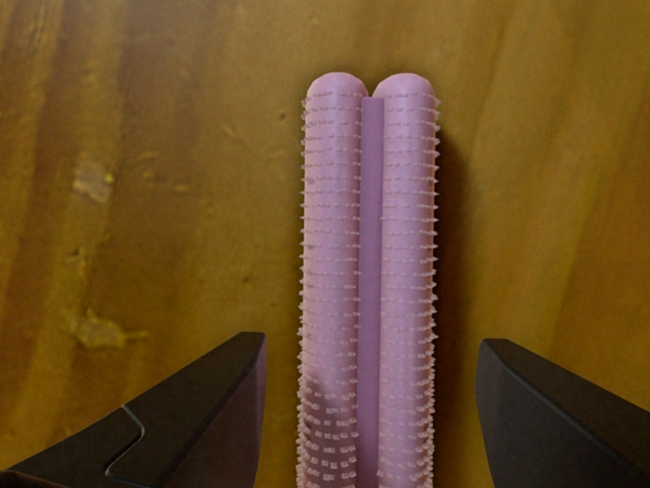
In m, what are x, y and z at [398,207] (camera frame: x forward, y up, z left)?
(0.117, 0.006, -0.013)

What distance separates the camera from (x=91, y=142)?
141 millimetres

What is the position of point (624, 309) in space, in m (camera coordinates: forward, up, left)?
(0.141, -0.014, -0.063)

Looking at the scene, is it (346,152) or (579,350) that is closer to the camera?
(346,152)

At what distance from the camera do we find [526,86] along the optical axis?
14.0 cm

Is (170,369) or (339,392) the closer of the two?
(339,392)

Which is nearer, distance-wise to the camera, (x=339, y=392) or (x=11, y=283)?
(x=339, y=392)

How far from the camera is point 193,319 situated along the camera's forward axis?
0.14 m

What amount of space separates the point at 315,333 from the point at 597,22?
0.09 metres

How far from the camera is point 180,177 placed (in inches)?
5.54

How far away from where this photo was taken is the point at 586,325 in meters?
0.14

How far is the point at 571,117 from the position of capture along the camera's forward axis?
0.14m

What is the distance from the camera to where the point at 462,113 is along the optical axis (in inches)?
5.51

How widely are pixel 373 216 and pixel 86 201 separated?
6.2cm

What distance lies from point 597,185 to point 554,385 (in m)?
0.07

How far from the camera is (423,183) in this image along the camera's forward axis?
0.385 ft
